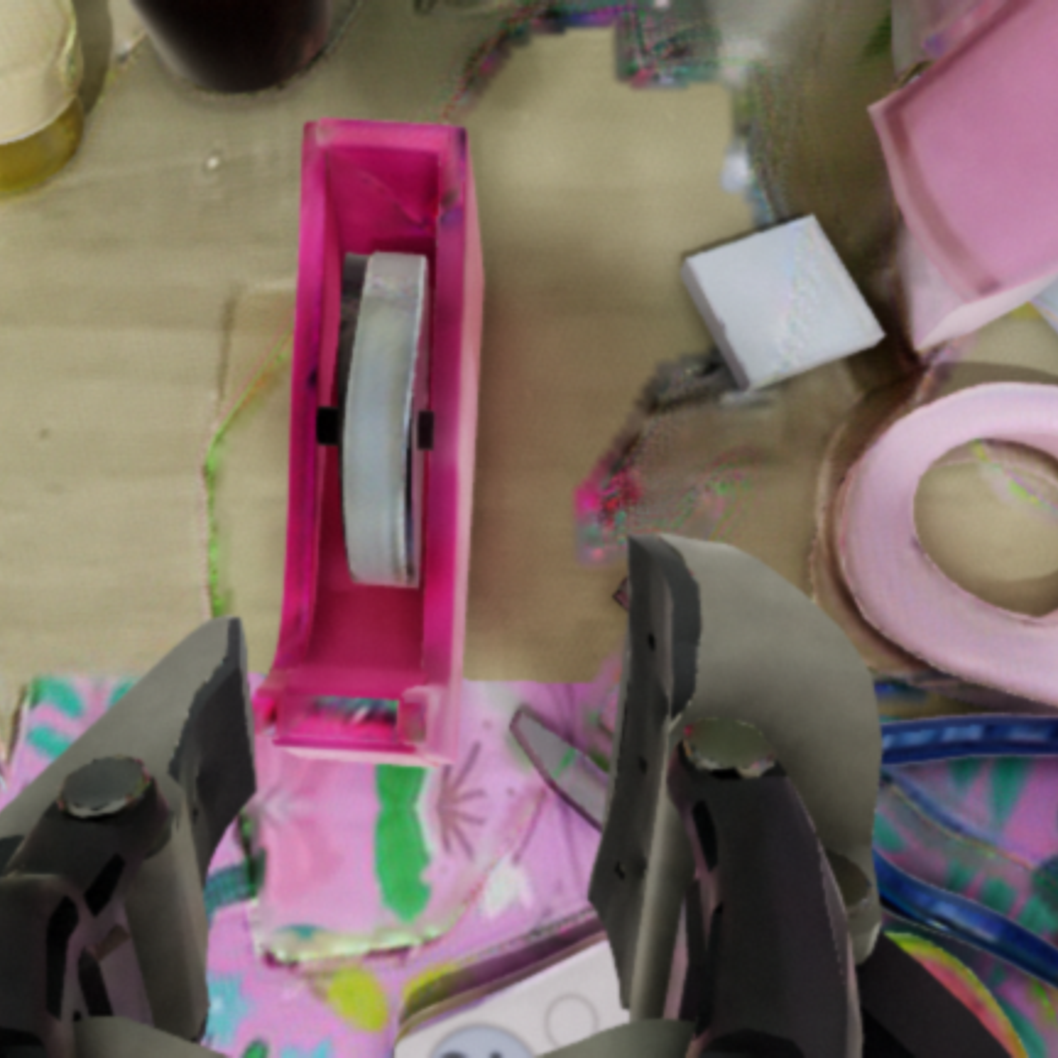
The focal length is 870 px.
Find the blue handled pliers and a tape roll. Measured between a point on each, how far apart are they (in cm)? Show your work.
Blue handled pliers: at (951, 733), depth ≈ 26.6 cm
Tape roll: at (378, 346), depth ≈ 19.0 cm
Gap in the image plane ≈ 19.6 cm
Depth gap = 26.6 - 19.0 = 7.6 cm
Straight-line distance = √(gap in the image plane² + depth gap²) = √(19.6² + 7.6²) = 21.0 cm
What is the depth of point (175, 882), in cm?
8.3
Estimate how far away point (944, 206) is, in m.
0.234
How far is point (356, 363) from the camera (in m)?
0.189
